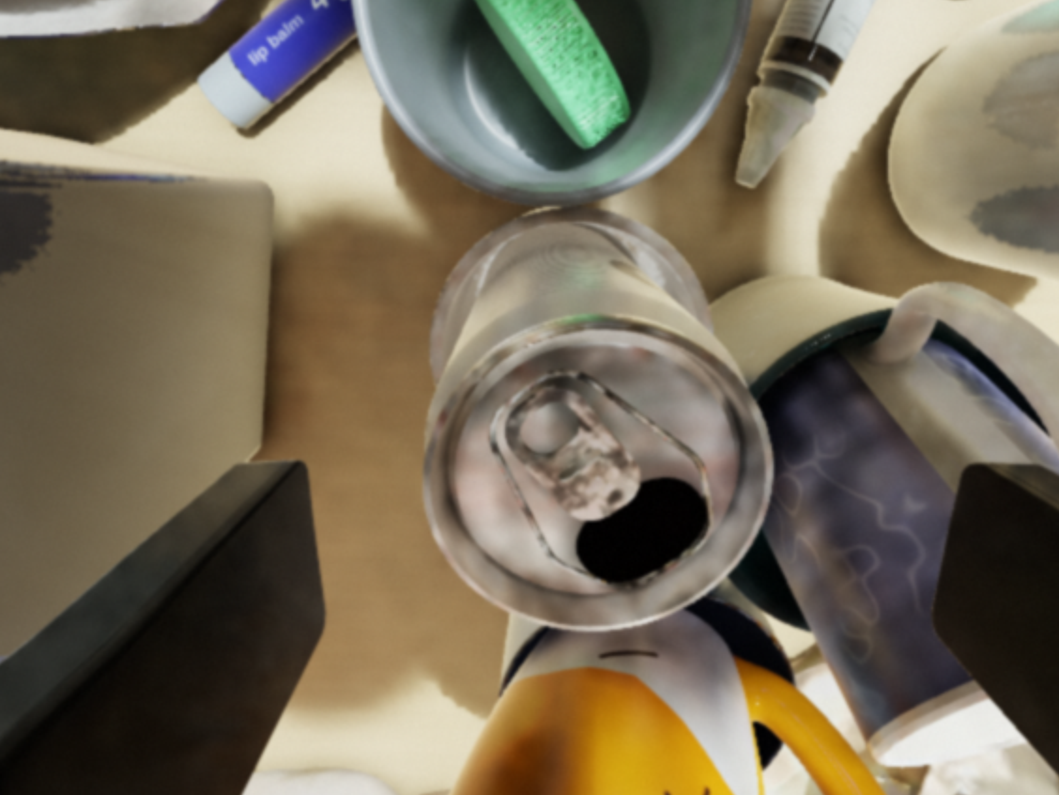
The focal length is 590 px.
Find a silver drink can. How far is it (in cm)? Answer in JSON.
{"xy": [554, 369], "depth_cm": 8.9}
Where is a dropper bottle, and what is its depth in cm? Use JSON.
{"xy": [812, 15], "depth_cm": 18.7}
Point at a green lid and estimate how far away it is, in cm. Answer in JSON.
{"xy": [567, 66], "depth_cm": 15.6}
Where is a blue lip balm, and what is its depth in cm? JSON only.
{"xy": [243, 68], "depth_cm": 19.4}
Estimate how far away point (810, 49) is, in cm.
18.9
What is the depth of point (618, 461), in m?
0.092
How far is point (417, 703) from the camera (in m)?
0.304
